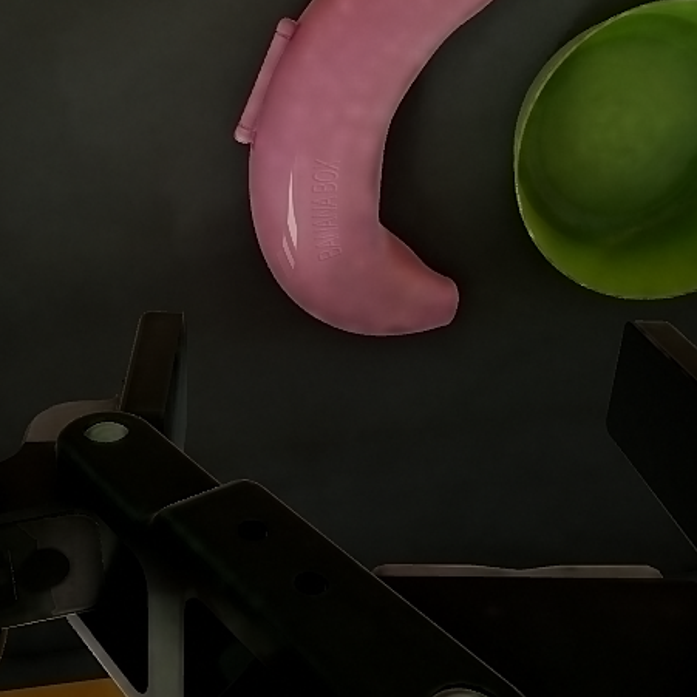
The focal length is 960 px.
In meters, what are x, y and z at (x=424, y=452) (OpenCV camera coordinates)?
(0.037, 0.051, 0.486)

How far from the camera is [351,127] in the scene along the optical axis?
0.37m

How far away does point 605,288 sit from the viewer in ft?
1.34

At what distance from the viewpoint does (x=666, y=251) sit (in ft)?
1.42

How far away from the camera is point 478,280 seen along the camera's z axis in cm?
44.9

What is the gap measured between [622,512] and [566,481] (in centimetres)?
3.6

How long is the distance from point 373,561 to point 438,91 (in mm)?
245

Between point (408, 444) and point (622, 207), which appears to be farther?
point (408, 444)

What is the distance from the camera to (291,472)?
1.590 feet

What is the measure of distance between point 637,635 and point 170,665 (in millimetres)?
45

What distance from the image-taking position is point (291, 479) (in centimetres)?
48.7

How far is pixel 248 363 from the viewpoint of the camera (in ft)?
1.50

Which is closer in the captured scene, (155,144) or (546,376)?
(155,144)

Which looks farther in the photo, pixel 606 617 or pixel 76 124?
pixel 76 124

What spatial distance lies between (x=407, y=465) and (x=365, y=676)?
41.6 centimetres

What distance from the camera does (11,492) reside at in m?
0.11

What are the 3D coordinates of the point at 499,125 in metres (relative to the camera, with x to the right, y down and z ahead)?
(0.066, -0.097, 0.419)

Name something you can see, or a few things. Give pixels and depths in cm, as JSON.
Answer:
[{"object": "green bowl", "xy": [608, 152], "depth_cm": 42.8}, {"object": "pink curved toy", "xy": [367, 71], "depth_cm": 35.9}]
